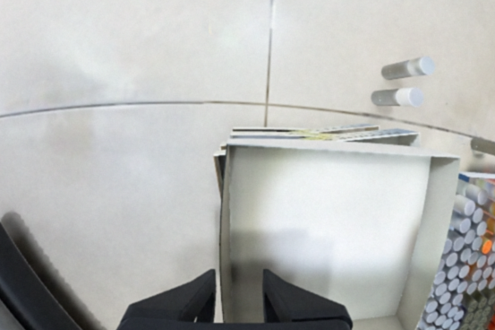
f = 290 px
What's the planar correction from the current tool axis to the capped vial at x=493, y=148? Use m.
The in-plane displacement from the gripper axis to the capped vial at x=493, y=148 amounts to 0.311 metres to the right and 0.074 metres up.

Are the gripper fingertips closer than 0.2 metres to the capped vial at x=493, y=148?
No

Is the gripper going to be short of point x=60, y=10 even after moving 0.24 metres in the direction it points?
No

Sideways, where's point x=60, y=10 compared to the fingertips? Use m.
I'd say 0.221 metres to the left.

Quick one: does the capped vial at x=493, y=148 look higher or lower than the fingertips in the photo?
The capped vial at x=493, y=148 is higher in the photo.

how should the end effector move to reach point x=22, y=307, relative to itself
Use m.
Estimate: 0.270 metres to the left, 0.115 metres down and 0.077 metres forward.

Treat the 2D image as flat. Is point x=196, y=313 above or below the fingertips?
In the 2D image, point x=196, y=313 is below the fingertips.

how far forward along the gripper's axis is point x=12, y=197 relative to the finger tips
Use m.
Close to 0.171 metres.

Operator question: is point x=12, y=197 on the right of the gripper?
No

